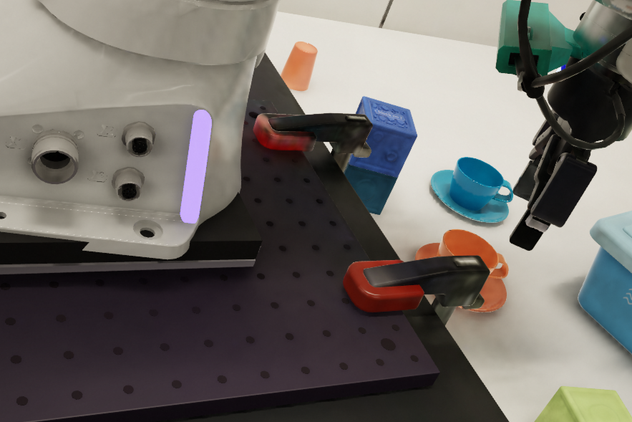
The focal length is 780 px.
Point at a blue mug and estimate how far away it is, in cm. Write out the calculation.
Position in the image: (479, 186)
Endpoints: (451, 177), (513, 197)
Size in pixels = √((513 − 451)² + (197 − 177)²) = 65 px
Real size ≈ 7.5 cm
Depth = focal length × real size ÷ size in pixels = 780 × 7.5 ÷ 65 = 90.0 cm
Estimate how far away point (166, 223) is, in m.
0.451
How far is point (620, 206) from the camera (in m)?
1.041
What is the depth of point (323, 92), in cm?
103.0
